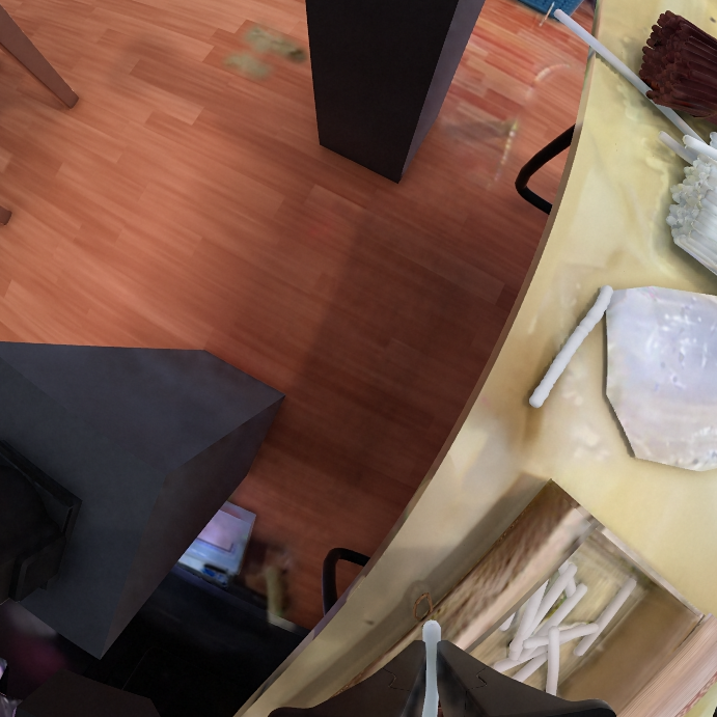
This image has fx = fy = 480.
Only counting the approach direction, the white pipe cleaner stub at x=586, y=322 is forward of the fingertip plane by 3.2 inches.
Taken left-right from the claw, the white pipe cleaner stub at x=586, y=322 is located 3.1 inches right.
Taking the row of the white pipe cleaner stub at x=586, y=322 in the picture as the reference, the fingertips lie below it.
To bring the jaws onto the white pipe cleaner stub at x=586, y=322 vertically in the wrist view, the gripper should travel 4.6 inches up.
